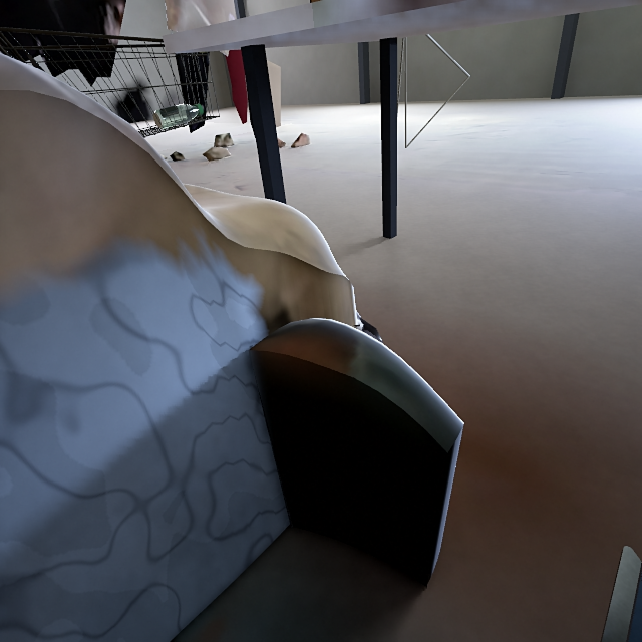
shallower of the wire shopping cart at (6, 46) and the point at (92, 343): the point at (92, 343)
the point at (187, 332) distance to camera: 41.1 cm
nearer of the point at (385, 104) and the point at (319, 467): the point at (319, 467)
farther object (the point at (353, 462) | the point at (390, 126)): the point at (390, 126)
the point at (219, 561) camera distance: 54.9 cm
